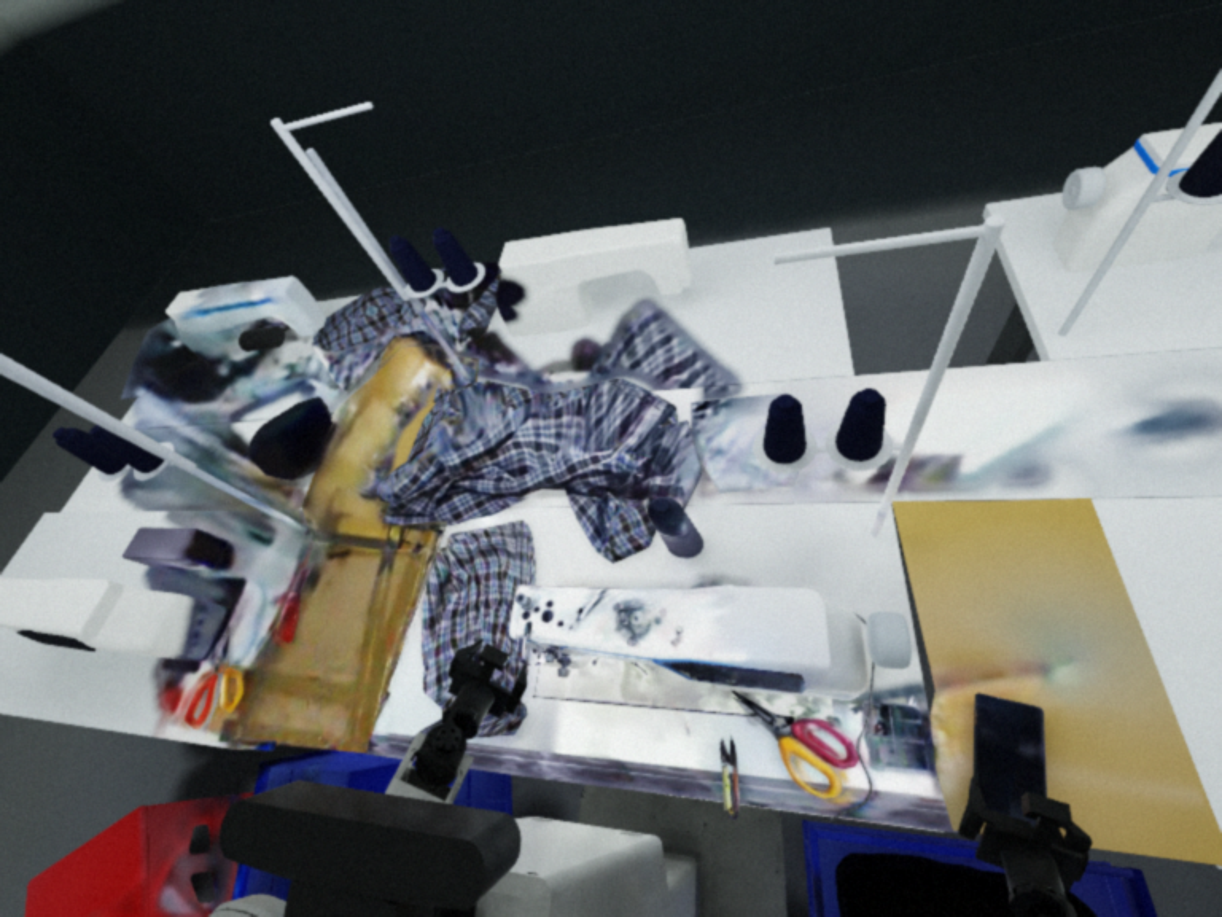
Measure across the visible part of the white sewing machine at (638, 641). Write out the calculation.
True span ≈ 55.4 cm
Edges: (509, 632), (865, 658)
Span in pixels = √((865 − 509)² + (658 − 632)²) = 357 px
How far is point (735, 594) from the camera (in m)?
0.807
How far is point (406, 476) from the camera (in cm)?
126.5
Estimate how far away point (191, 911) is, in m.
1.434
